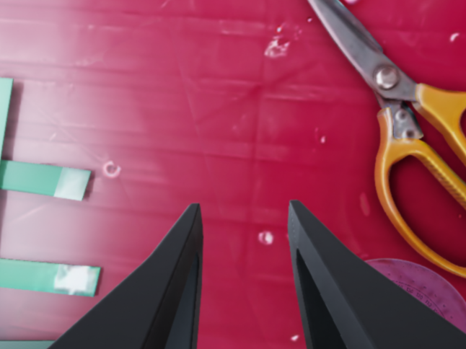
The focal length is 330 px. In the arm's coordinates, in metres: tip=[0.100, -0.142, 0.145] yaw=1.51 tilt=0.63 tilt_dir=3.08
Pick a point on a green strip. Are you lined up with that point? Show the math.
Green strip: pixel (76, 278)
Where the gripper would land if lowered straight down: (241, 192)
Offset right in the picture ~ -0.103 m
Offset up in the picture ~ -0.047 m
Picture right, in the arm's axes = (cos(yaw), sin(yaw)) = (cos(1.51), sin(1.51)) = (0.061, 0.998)
Picture up, in the arm's axes = (-sin(yaw), cos(yaw)) = (-0.998, 0.061)
Move = offset right * picture right + offset up * picture up = -0.103 * (0.061, 0.998) + (-0.047) * (-0.998, 0.061) = (0.041, -0.106) m
Goal = tip + move = (0.100, -0.142) + (0.041, -0.106) = (0.141, -0.248) m
Distance to move = sqrt(0.041**2 + (-0.106)**2) = 0.114 m
Lined up (within 0.02 m)? 0.114 >= 0.02, so no
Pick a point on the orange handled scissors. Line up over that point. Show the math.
Orange handled scissors: pixel (395, 122)
Where the gripper would land if lowered straight down: (241, 192)
Offset right in the picture ~ 0.092 m
Offset up in the picture ~ 0.038 m
Picture right, in the arm's axes = (cos(yaw), sin(yaw)) = (cos(1.51), sin(1.51)) = (0.061, 0.998)
Picture up, in the arm's axes = (-sin(yaw), cos(yaw)) = (-0.998, 0.061)
Move = offset right * picture right + offset up * picture up = 0.092 * (0.061, 0.998) + 0.038 * (-0.998, 0.061) = (-0.032, 0.094) m
Goal = tip + move = (0.100, -0.142) + (-0.032, 0.094) = (0.068, -0.048) m
Distance to move = sqrt((-0.032)**2 + 0.094**2) = 0.099 m
Already lined up (within 0.02 m)? 0.099 >= 0.02, so no
